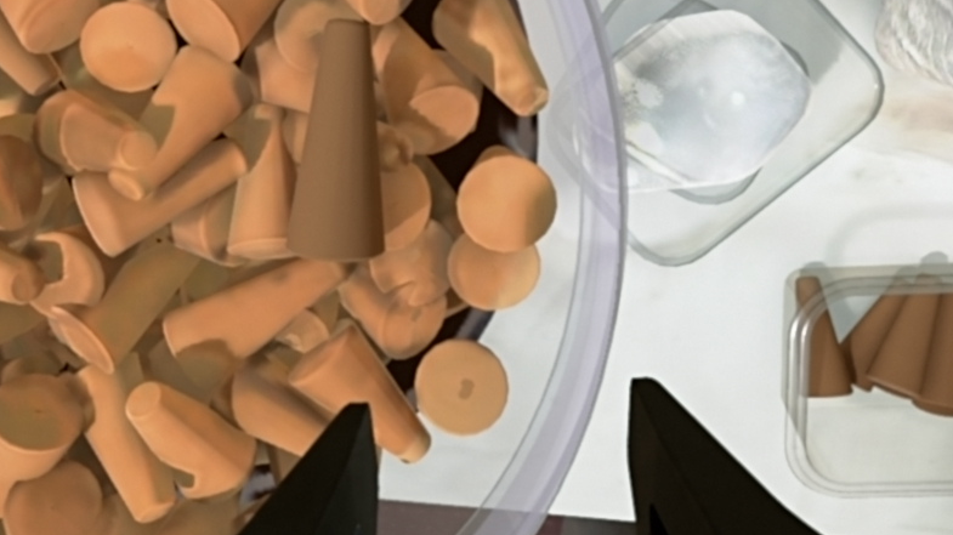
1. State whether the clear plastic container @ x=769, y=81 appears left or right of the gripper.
right
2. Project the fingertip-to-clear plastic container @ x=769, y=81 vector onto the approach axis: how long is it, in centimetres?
about 15.2 cm
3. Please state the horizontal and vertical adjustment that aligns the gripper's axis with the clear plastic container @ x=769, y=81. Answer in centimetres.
8.2 cm to the right and 1.3 cm down
